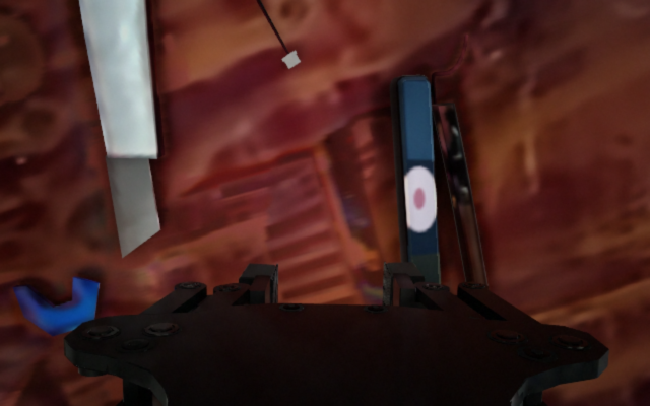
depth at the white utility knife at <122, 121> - 0.201 m
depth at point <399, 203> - 0.207 m
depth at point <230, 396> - 0.074 m
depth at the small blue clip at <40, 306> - 0.218 m
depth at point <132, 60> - 0.197 m
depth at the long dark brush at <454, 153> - 0.199 m
